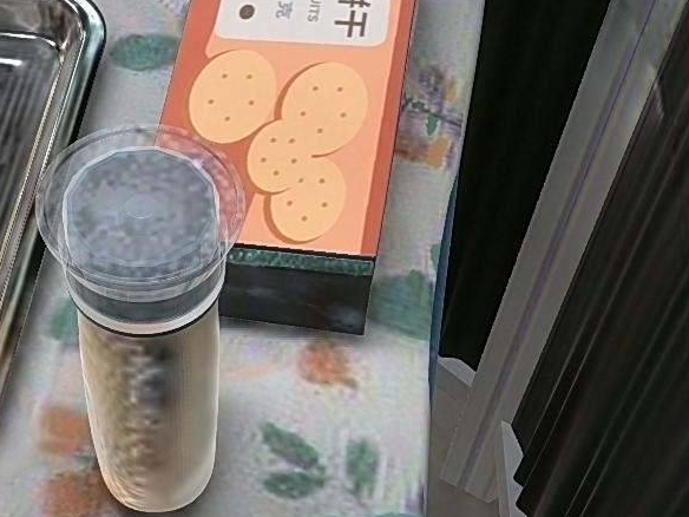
Question: Is pixel (43, 46) nearer to the point the photo was taken from than the beige bottle at (129, 394)?
Options: Yes | No
Answer: No

Question: Check whether the distance from the camera to pixel (432, 45) is below 100 centimetres.
Options: No | Yes
Answer: Yes

Question: For my depth test, please say which of pixel (372, 257) and pixel (407, 194) is the farther object.
Options: pixel (372, 257) | pixel (407, 194)
Answer: pixel (407, 194)

Question: How much distance lies between pixel (43, 46) and the beige bottle at (129, 394), point to point?
Options: 18.0 centimetres | 25.9 centimetres | 37.2 centimetres | 12.6 centimetres
Answer: 25.9 centimetres

Question: Need depth of pixel (323, 221) from the camera.
Options: 104.8 centimetres | 52.6 centimetres
Answer: 52.6 centimetres

